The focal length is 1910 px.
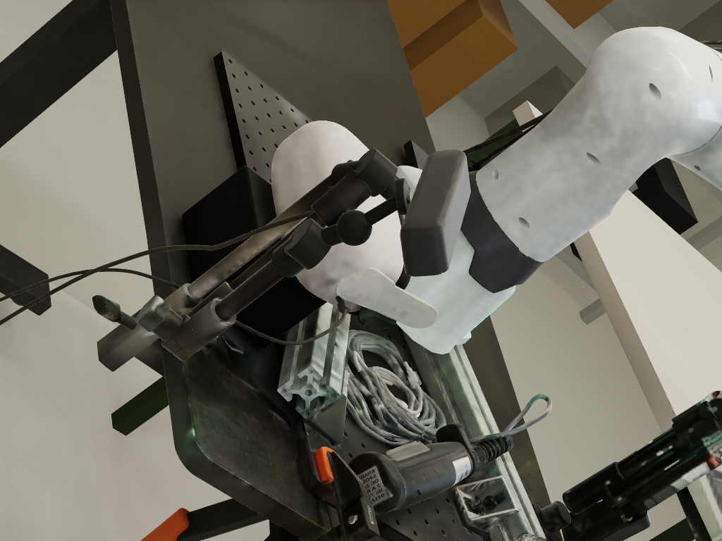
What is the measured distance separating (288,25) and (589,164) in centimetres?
64.9

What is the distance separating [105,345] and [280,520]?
8.31 inches

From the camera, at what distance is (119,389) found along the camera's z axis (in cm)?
302.2

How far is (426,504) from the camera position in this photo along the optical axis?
176.0 centimetres

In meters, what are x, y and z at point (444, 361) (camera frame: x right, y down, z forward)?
(0.084, 0.091, 1.916)

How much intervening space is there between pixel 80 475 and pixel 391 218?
127.2 cm

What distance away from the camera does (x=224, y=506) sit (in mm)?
1683

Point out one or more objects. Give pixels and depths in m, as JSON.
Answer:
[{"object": "black cylinder", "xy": [417, 479], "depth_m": 1.661}]

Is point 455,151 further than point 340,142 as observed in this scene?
No

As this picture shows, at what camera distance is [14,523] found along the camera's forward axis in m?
2.587

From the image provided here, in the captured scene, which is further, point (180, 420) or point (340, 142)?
point (340, 142)

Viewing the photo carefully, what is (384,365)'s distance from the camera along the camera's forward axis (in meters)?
1.875

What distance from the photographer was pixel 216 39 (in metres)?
2.071

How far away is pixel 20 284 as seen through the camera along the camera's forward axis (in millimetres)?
2802

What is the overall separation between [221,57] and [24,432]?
0.912 meters

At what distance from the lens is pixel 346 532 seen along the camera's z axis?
1571 mm

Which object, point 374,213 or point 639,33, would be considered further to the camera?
point 639,33

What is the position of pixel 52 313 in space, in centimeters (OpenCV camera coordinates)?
(-48.3, 6.7, 299.2)
